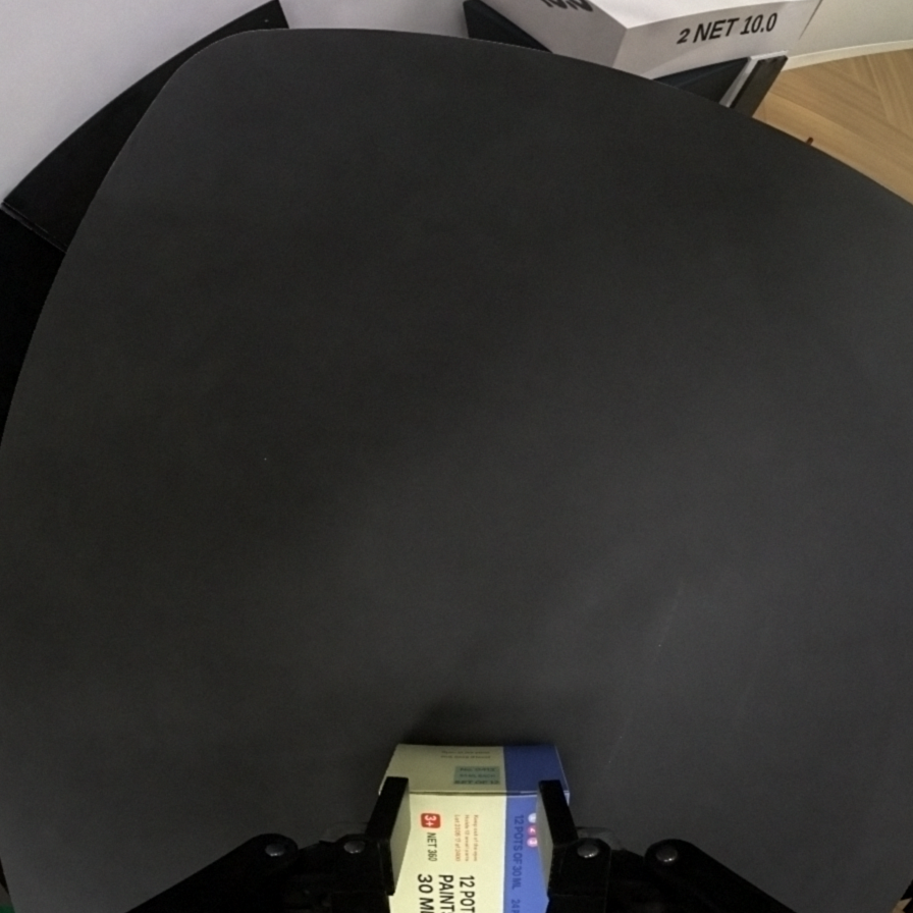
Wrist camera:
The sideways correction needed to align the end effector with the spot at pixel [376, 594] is 4cm to the left.
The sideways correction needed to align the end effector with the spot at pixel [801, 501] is 16cm to the right.
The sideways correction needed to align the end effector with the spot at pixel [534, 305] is 3cm to the right.
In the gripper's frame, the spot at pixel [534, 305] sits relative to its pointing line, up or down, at 19cm up.
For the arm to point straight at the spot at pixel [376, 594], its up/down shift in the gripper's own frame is 6cm up.
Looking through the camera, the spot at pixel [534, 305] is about 22cm away.
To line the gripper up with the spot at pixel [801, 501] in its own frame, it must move 10cm up.
